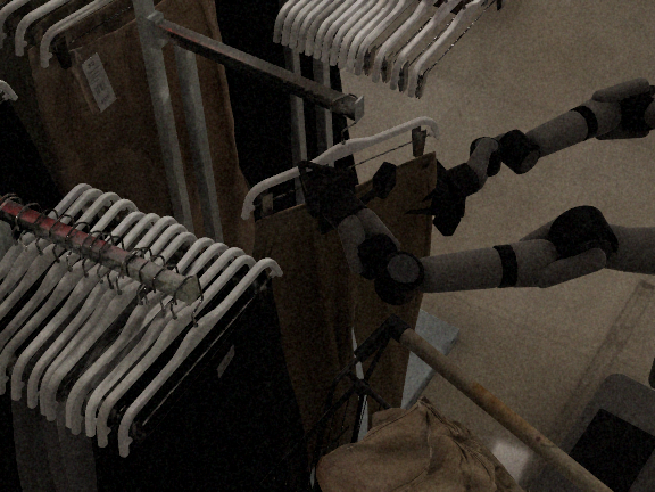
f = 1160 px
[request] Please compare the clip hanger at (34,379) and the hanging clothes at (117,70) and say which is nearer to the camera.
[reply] The clip hanger, I think.
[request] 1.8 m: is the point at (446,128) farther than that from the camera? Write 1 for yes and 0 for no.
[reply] 1
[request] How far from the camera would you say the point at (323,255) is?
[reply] 1.95 m or so.
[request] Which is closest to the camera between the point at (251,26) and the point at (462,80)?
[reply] The point at (251,26) sits closer.
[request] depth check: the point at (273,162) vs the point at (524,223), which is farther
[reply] The point at (524,223), by depth.
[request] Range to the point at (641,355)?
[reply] It's roughly 3.00 m from the lens.
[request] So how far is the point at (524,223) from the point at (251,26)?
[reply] 1.36 m
